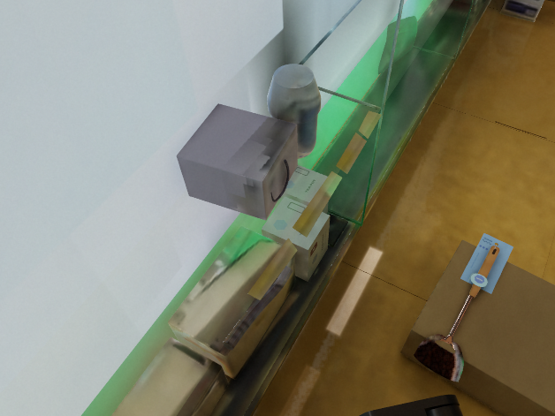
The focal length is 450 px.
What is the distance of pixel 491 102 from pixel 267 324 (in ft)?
4.217

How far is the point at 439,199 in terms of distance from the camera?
4.562 ft

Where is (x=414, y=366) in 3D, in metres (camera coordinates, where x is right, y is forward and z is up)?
(0.334, 1.069, -0.390)

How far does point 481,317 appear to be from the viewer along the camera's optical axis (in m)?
0.988

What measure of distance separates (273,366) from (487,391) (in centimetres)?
48.5

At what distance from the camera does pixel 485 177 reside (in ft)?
4.713

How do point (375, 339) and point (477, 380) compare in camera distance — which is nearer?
point (477, 380)

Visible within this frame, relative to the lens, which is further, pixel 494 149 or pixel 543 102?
pixel 543 102

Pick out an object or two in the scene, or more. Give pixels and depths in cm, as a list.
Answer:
- grey box (211,170): 63.5 cm
- grey rounded container (286,94): 65.5 cm
- blue carded spatula (482,278): 102.9 cm

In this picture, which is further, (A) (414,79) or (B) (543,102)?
(B) (543,102)

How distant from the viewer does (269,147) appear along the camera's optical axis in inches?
25.47

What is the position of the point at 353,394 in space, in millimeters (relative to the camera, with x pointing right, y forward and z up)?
(181, 1038, -441)

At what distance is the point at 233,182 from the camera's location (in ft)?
2.086

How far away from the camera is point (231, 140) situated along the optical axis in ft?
2.164

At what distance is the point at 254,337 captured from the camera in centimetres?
87.9

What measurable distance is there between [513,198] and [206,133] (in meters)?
1.110

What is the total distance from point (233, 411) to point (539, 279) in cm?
76.9

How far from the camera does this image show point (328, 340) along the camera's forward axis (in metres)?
1.123
